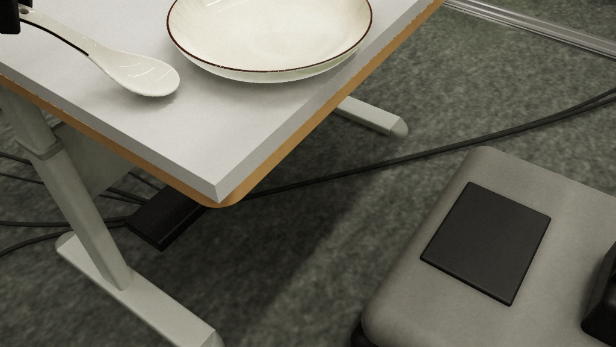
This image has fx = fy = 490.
### How much distance separates the camera from point <561, 172>? In millimetres, please.
1161mm.

### Length of the straight line joining point <107, 332> and the white ceramic spoon at <159, 74>? In millimetres, please.
682mm.

### What distance separates point <476, 25> from the camera? In millimetres, please.
1618mm.

### Okay, point <127, 181> versus the white ceramic spoon at <159, 74>: which one's closer to the camera?
The white ceramic spoon at <159, 74>.

### If I'm looking through this camera, how far away is point <163, 257>? In millimetres, please.
1021mm.

### Check whether the distance from the camera to point <154, 268> exceeds 400mm.
Yes.

### i need the depth for point <598, 219>
In millimetres, please.
831mm.

### Give the depth of point <107, 332> relative to the camera. In millimetres, please.
910mm.

